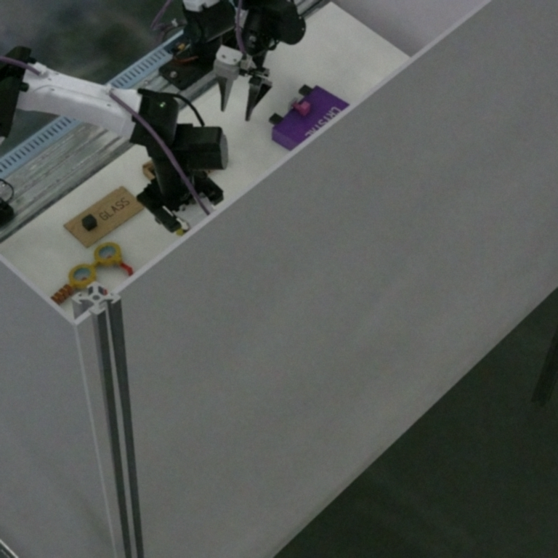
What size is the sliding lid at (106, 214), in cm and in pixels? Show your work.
Physical size: about 13.4 cm
Edge pixels: (74, 237), (133, 196)
Apparent size = sqrt((133 - 74)^2 + (237 - 196)^2) = 72 px
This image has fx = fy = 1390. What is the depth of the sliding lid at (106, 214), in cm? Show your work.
Depth = focal length * physical size / apparent size = 1390 * 13.4 / 72 = 258.7 cm
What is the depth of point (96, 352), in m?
1.321
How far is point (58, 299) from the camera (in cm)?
237.0
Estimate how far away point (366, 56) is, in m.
2.725
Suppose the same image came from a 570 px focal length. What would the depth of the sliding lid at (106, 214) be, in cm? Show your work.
Depth = focal length * physical size / apparent size = 570 * 13.4 / 72 = 106.1 cm
